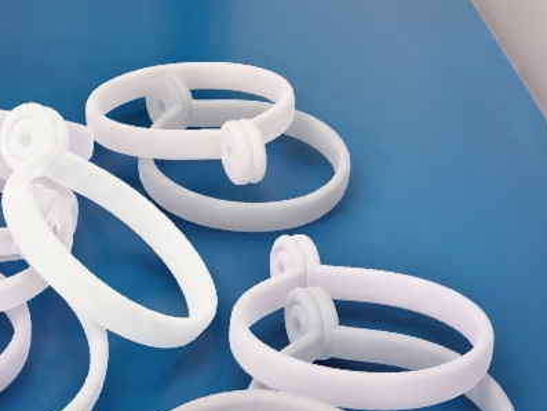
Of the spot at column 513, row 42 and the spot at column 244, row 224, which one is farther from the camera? Of the pair the spot at column 244, row 224 and the spot at column 513, row 42, the one farther out is the spot at column 513, row 42.
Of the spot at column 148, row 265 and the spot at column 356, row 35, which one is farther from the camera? Of the pair the spot at column 356, row 35 and the spot at column 148, row 265, the one farther out is the spot at column 356, row 35.
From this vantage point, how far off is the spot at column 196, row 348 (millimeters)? The range from the camera to the spot at column 196, row 348 is 277 millimetres.
